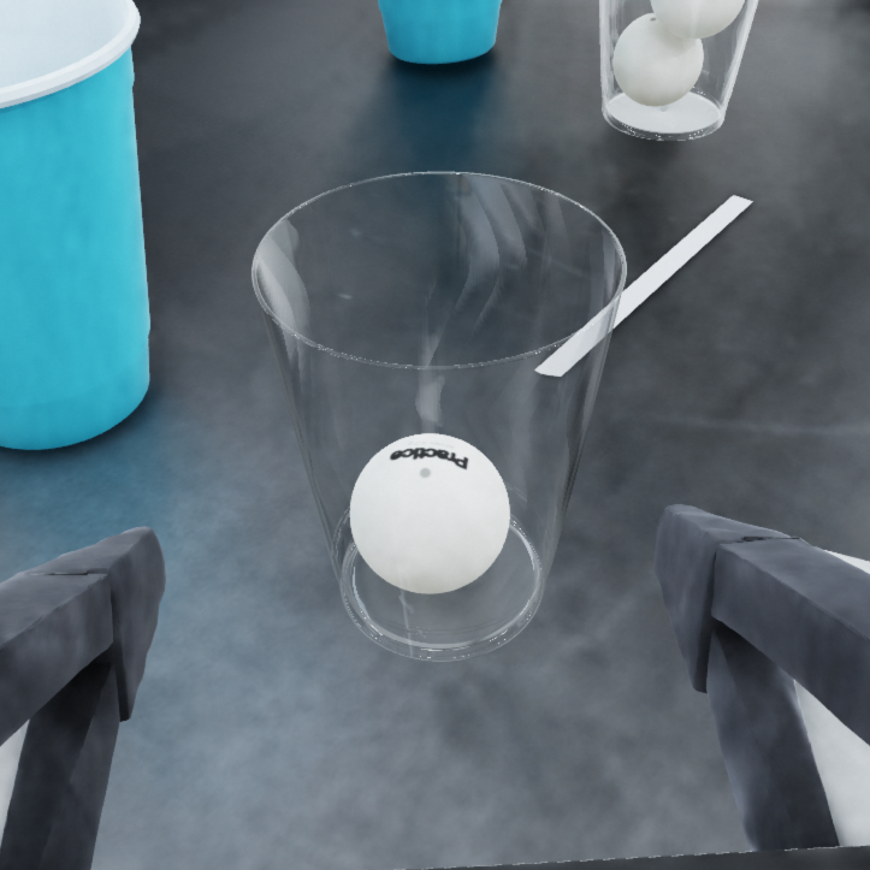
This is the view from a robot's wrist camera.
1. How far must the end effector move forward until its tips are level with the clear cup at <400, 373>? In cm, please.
3.1 centimetres
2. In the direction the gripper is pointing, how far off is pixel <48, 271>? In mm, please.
124 millimetres
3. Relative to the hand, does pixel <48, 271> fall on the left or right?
left
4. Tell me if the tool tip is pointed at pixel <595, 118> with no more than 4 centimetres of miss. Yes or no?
no
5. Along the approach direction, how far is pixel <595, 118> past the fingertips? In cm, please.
35.7 centimetres
